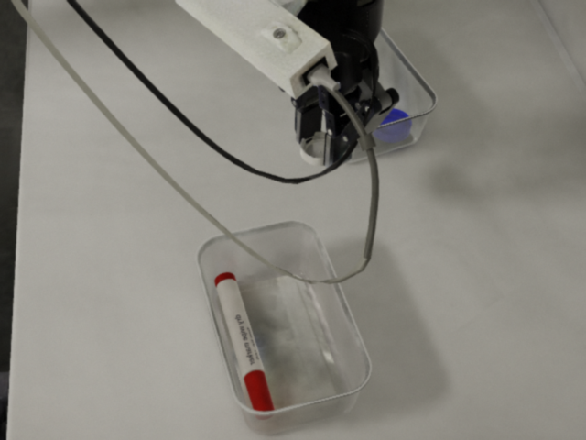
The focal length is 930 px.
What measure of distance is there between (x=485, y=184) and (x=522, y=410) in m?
0.240

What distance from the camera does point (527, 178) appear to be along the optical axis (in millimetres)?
882

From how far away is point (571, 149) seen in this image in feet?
2.978

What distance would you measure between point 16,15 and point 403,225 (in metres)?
1.966

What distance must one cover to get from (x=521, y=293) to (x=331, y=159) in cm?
20.5

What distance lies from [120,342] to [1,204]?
1.410m

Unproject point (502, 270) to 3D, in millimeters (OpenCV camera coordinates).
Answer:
(182, 44, 807)

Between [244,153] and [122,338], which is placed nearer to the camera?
[122,338]

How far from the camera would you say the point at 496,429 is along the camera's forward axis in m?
0.706

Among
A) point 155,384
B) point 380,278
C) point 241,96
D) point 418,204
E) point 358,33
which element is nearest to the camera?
point 358,33

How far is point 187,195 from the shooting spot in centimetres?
58.4

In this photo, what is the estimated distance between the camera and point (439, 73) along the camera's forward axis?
982mm

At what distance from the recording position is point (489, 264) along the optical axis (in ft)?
2.664

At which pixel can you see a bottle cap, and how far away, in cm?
[315,146], 76.6 cm

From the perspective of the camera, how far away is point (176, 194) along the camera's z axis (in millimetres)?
863

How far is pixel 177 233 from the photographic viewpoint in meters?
0.832

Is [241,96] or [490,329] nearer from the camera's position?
[490,329]

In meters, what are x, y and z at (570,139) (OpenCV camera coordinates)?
(0.275, -0.079, 0.917)
